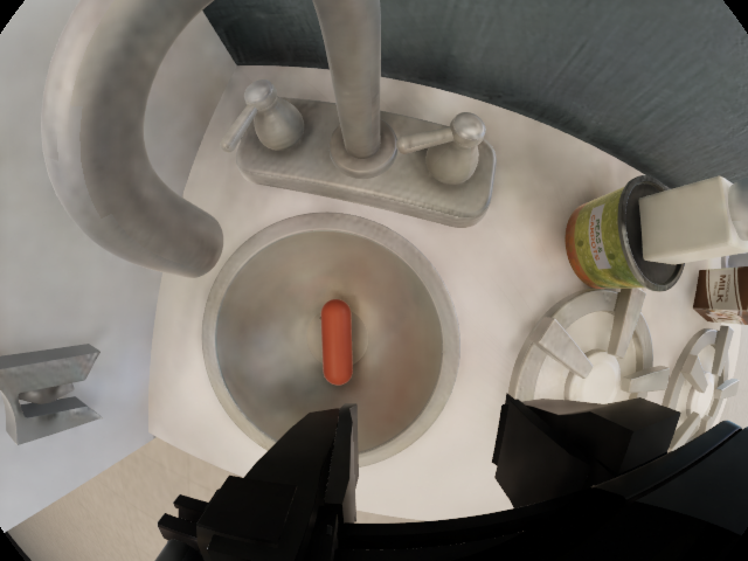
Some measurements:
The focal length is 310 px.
From what the wrist cam shows, up or down to be dead-on the silver-capped container seen at (680, 231)?
Answer:
Up, in its own frame.
From what the wrist cam shows, up or down to be dead-on the tap handle seen at (274, 115)?
Answer:
Up, in its own frame.
From what the wrist cam shows, up or down to be dead-on the point at (352, 250)?
Answer:
Up, in its own frame.
From what the wrist cam shows, up or down to be dead-on the point at (325, 240)?
Answer:
Up, in its own frame.
From what the wrist cam shows, up or down to be dead-on the point at (423, 223)?
Answer:
Up, in its own frame.
